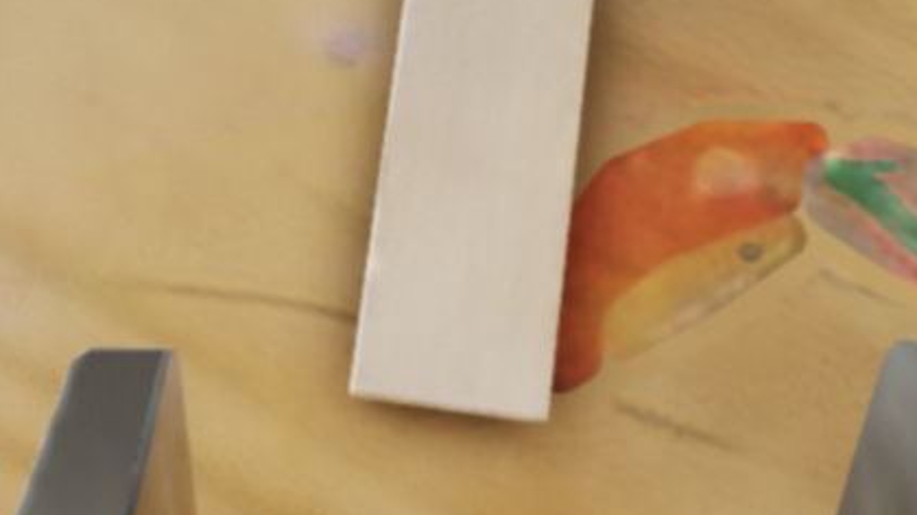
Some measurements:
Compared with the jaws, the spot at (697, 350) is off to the right.
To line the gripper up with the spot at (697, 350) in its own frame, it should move 1.4 in to the right and 1.4 in down.
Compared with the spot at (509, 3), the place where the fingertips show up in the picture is lower.
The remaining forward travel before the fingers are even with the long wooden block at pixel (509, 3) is 2.9 in.
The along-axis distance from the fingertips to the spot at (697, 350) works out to 2.2 in.
